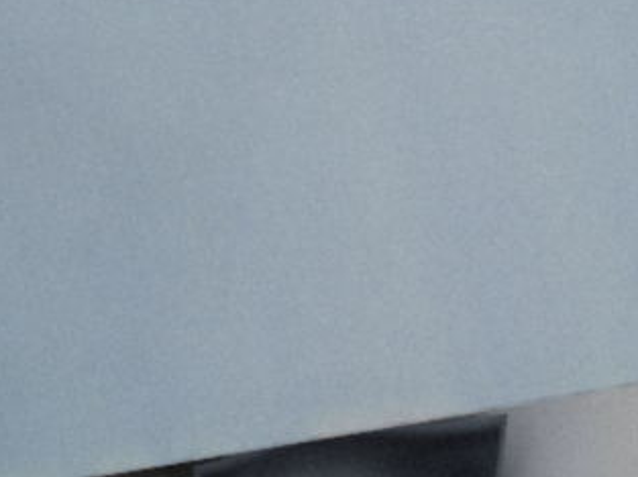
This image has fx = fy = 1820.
Input: How far is it from the surface at <92, 249> over to the surface at <547, 300>? Roughly is fine. Tell me briefly.
Output: My estimate is 7 cm.
Input: Which object, the surface at <547, 300> or the surface at <92, 249>, has more distance to the camera? Tell me briefly.
Output: The surface at <92, 249>.
Input: Compute the depth of the surface at <551, 378> in camera coordinates. Roughly is fine. Tell me briefly.
Output: Maybe 22 cm.
Input: How much distance lies between the surface at <186, 367> and the surface at <551, 378>, point to point? Roughly is fine. Tell me briefly.
Output: Looks like 5 cm.
Input: Does the gap between the lens and the surface at <310, 308> exceed 18 cm? (yes/no)
Output: yes
Input: Please tell me the depth of the surface at <186, 367> as seen from the camera. Roughly is fine. Tell me briefly.
Output: I'd estimate 25 cm.
Input: How far away from the viewer does the surface at <371, 247> sit? Roughly is fine. Tell me briefly.
Output: Roughly 23 cm from the viewpoint.
